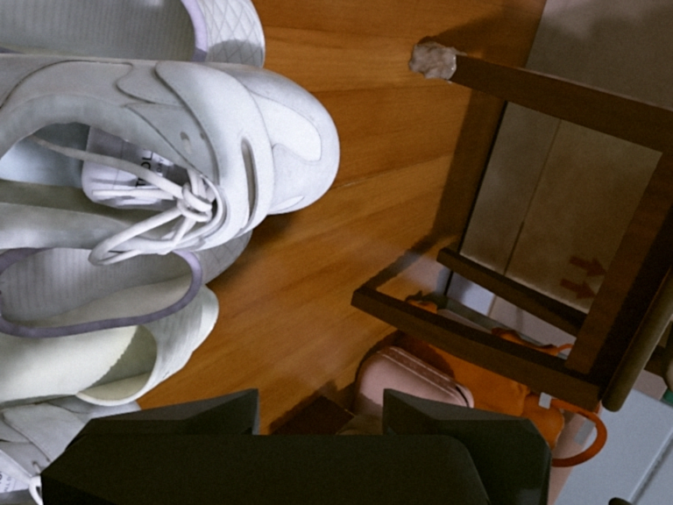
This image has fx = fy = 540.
(1) Is the spot at <590, 252> at a shallower depth than the white sneaker located at <88, 184>? True or false?
Solution: false
(2) Is the spot at <153, 427> at a shallower depth than the spot at <662, 20>? True or false?
Solution: true
(3) Is the spot at <60, 299> at a shallower depth than the spot at <276, 51>? True or false?
Solution: true
(4) Is the spot at <237, 181> at a shallower depth than the spot at <602, 430>? True or false?
Solution: true
(5) What distance separates the spot at <153, 427> from the white sneaker located at <88, 184> in millimeters?
Solution: 234 millimetres
